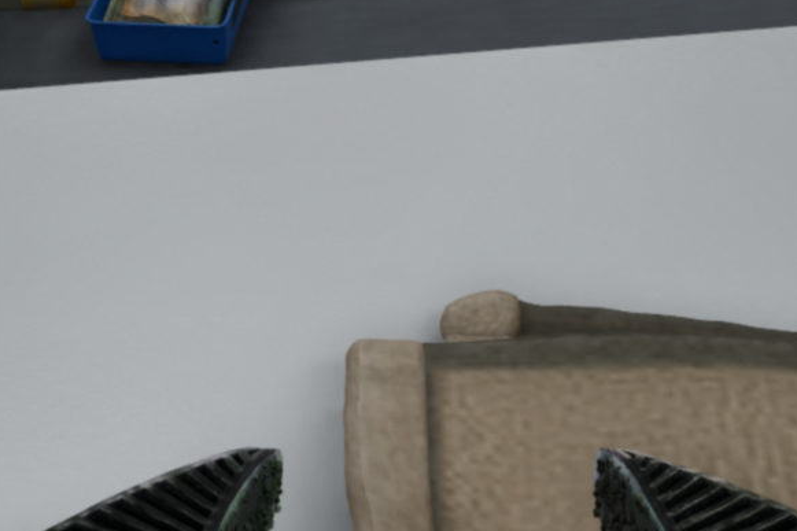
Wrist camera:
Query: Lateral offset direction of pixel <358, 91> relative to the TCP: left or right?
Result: left
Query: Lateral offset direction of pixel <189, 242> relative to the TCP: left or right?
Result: left
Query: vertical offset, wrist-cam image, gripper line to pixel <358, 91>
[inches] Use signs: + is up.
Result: +0.7
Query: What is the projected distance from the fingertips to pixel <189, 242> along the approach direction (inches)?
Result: 4.3
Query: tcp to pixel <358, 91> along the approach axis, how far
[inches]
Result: 6.7
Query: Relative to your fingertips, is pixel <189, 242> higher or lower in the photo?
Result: higher
